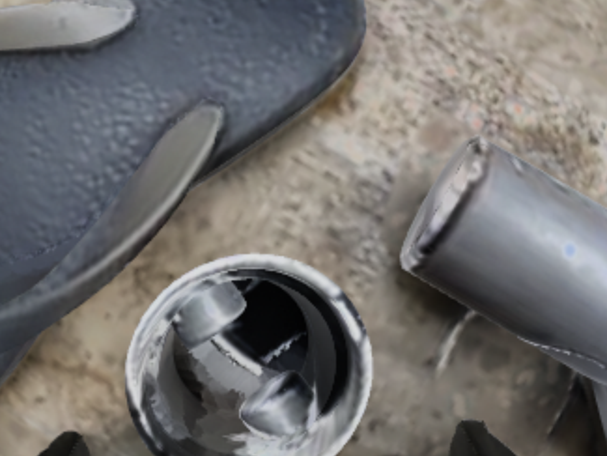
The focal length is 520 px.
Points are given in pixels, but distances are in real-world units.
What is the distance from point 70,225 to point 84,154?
2.4 centimetres

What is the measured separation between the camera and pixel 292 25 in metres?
0.166

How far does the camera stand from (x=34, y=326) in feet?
0.397

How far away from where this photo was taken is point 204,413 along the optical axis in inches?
5.89

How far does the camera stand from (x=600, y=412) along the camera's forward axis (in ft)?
0.585

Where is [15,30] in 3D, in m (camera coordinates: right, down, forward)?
(-0.089, -0.060, 0.135)

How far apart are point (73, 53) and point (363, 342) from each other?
0.438ft

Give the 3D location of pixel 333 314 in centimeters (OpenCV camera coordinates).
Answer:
(0.7, 2.1, 12.3)

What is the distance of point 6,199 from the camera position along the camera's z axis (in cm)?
15.7

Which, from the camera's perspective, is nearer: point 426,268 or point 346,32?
point 426,268

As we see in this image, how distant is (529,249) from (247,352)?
92 millimetres

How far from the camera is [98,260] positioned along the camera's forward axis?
128mm

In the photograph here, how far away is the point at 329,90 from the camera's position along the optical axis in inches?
6.92

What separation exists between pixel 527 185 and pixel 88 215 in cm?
13.2

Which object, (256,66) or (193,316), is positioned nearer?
(193,316)

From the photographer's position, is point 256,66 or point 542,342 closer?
point 542,342

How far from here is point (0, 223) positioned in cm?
15.6
